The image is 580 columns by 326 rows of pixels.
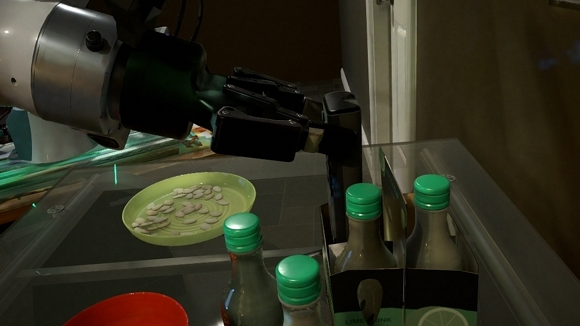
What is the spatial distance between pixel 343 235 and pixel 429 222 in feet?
0.263

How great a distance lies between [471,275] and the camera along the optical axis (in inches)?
13.26

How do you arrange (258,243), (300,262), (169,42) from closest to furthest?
1. (300,262)
2. (258,243)
3. (169,42)

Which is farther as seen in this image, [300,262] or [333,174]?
[333,174]

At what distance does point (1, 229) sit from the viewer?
0.855 metres

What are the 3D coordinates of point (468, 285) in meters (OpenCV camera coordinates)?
(0.129, 0.089, 0.340)

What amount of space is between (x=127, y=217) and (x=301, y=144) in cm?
40.2

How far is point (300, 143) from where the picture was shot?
335mm

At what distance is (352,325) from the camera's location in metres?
0.356

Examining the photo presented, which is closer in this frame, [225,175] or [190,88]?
[190,88]

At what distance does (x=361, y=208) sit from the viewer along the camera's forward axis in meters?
0.327

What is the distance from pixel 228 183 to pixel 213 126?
0.413m

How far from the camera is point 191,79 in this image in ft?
1.101

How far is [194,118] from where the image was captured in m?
0.333

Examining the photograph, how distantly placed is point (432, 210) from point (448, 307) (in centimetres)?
7.7

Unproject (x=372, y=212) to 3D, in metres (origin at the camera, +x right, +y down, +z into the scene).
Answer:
(0.058, 0.035, 0.330)

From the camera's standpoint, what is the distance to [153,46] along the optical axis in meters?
0.329
